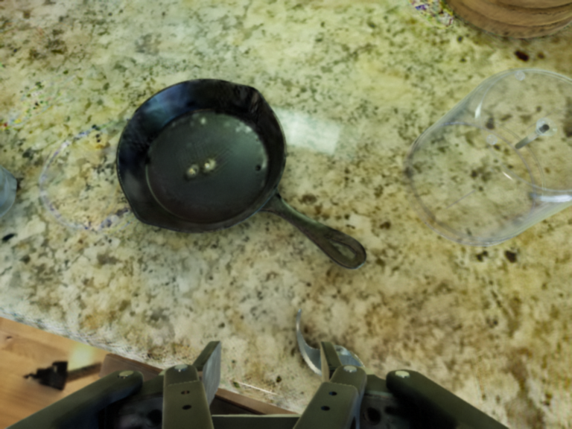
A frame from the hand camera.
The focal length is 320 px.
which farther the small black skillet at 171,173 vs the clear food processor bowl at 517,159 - the small black skillet
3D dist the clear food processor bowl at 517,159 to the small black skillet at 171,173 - 29.1 centimeters
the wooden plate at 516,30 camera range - 36.8 centimeters
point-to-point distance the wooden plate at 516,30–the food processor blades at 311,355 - 42.6 centimeters
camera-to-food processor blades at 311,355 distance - 26.8 centimeters
